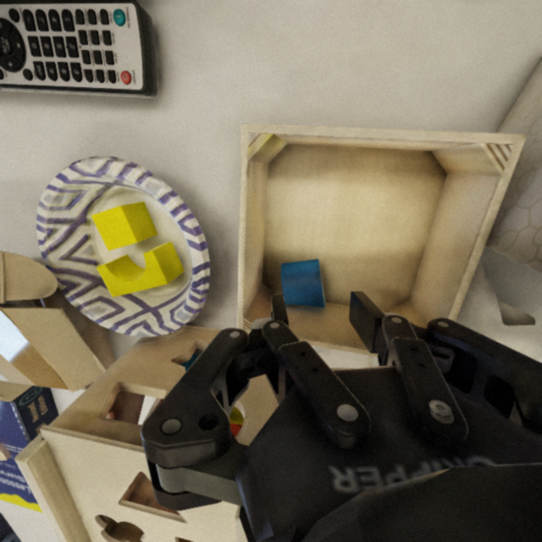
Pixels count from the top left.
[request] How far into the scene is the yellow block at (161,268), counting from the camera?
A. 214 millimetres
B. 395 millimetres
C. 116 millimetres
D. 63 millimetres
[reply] A. 214 millimetres
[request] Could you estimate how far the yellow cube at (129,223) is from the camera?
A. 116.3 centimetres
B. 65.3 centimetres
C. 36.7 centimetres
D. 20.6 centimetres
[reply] D. 20.6 centimetres
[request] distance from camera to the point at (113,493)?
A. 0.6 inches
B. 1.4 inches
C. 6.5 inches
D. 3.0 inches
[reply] C. 6.5 inches
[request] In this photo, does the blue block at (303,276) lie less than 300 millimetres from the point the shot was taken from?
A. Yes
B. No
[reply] A. Yes
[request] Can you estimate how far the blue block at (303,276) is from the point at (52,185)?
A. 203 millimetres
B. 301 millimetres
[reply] A. 203 millimetres
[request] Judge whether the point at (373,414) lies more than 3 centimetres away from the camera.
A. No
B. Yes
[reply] B. Yes
